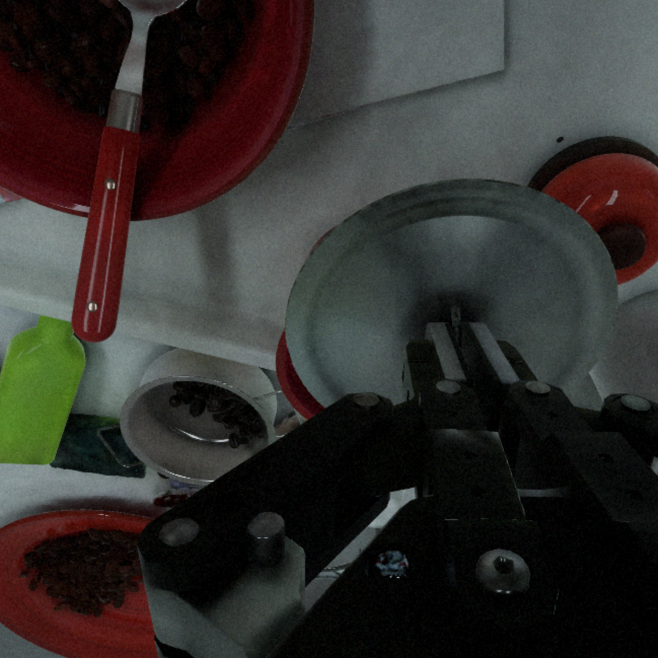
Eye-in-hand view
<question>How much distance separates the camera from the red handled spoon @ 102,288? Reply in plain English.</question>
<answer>The distance between the lens and the red handled spoon @ 102,288 is 236 millimeters.</answer>
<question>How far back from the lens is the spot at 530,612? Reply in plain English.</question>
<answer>The picture puts the spot at 530,612 at a depth of 65 millimeters.</answer>
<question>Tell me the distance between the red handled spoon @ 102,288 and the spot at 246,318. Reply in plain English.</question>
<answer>The estimated distance from the spot at 246,318 to the red handled spoon @ 102,288 is 112 millimeters.</answer>
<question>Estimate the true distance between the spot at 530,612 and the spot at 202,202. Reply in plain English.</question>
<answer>The straight-line distance between the spot at 530,612 and the spot at 202,202 is 206 millimeters.</answer>
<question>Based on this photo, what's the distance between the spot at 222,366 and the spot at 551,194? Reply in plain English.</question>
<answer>The distance of the spot at 222,366 from the spot at 551,194 is about 202 millimeters.</answer>
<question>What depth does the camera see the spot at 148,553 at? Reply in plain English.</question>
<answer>The depth of the spot at 148,553 is 82 millimeters.</answer>
